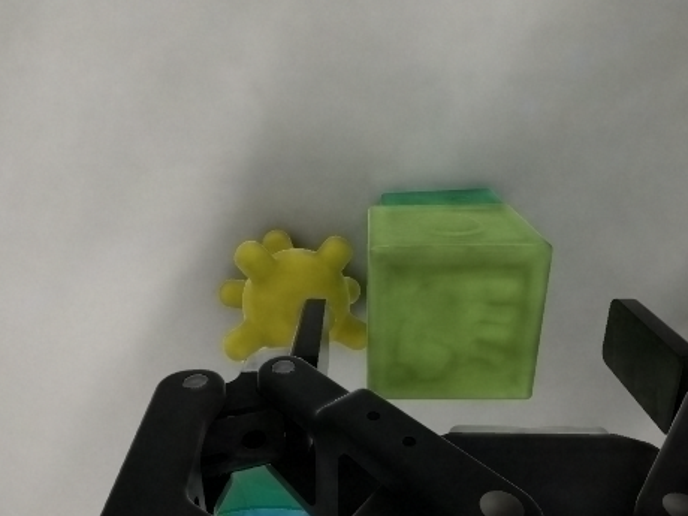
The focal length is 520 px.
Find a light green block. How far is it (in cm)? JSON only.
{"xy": [480, 298], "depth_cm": 15.7}
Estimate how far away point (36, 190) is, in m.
0.260
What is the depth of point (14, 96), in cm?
24.4
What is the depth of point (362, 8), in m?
0.228
